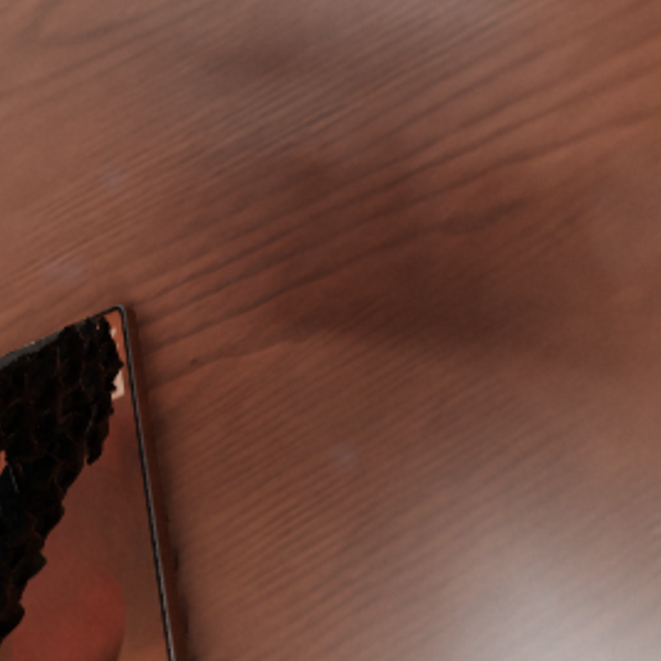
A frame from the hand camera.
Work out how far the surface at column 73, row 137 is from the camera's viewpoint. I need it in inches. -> 12.1 inches
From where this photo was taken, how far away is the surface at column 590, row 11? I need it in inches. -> 8.7 inches
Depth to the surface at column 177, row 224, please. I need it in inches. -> 11.1 inches
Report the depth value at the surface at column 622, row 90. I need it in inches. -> 8.5 inches
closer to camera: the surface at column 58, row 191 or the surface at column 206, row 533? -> the surface at column 206, row 533
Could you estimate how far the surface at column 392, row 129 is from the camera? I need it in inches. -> 9.8 inches
